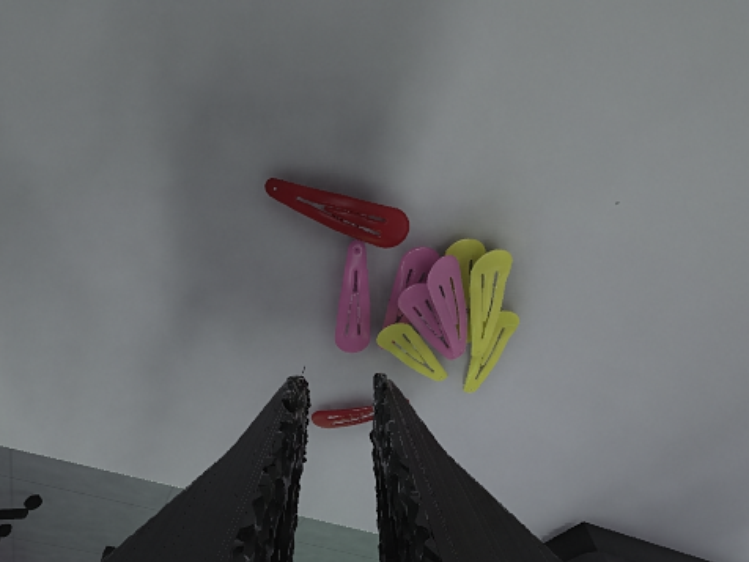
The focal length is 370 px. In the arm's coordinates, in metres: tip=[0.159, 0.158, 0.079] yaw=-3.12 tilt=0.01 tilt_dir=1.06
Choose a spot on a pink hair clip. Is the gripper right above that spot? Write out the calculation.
Pink hair clip: at (351, 343)
Where the gripper would land: (341, 314)
Offset right in the picture ≈ 0.004 m
Offset up in the picture ≈ -0.014 m
Picture right, in the arm's axes = (cos(yaw), sin(yaw)) = (cos(-3.12), sin(-3.12)) = (-1.000, -0.022)
Picture up, in the arm's axes = (-sin(yaw), cos(yaw)) = (0.022, -1.000)
Move = offset right · picture right + offset up · picture up = 0.004 · (-1.000, -0.022) + (-0.014) · (0.022, -1.000) = (-0.004, 0.014) m
New position = tip + move = (0.159, 0.158) + (-0.004, 0.014) = (0.155, 0.172) m
Distance to move = √((-0.004)² + 0.014²) = 0.015 m
Lined up (within 0.02 m)? 0.015 < 0.02, so yes
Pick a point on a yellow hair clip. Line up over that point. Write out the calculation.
Yellow hair clip: at (509, 323)
Where the gripper would land: (341, 314)
Offset right in the picture ≈ 0.060 m
Offset up in the picture ≈ -0.002 m
Picture right, in the arm's axes = (cos(yaw), sin(yaw)) = (cos(-3.12), sin(-3.12)) = (-1.000, -0.022)
Picture up, in the arm's axes = (-sin(yaw), cos(yaw)) = (0.022, -1.000)
Move = offset right · picture right + offset up · picture up = 0.060 · (-1.000, -0.022) + (-0.002) · (0.022, -1.000) = (-0.060, 0.001) m
New position = tip + move = (0.159, 0.158) + (-0.060, 0.001) = (0.099, 0.159) m
Distance to move = √((-0.060)² + 0.001²) = 0.060 m
Lined up before moving (within 0.02 m)? 0.060 ≥ 0.02, so no
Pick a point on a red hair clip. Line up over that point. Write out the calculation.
Red hair clip: at (400, 227)
Where the gripper would land: (341, 314)
Offset right in the picture ≈ 0.017 m
Offset up in the picture ≈ 0.032 m
Picture right, in the arm's axes = (cos(yaw), sin(yaw)) = (cos(-3.12), sin(-3.12)) = (-1.000, -0.022)
Picture up, in the arm's axes = (-sin(yaw), cos(yaw)) = (0.022, -1.000)
Move = offset right · picture right + offset up · picture up = 0.017 · (-1.000, -0.022) + 0.032 · (0.022, -1.000) = (-0.016, -0.032) m
New position = tip + move = (0.159, 0.158) + (-0.016, -0.032) = (0.143, 0.126) m
Distance to move = √((-0.016)² + (-0.032)²) = 0.036 m
Lined up before moving (within 0.02 m)? 0.036 ≥ 0.02, so no
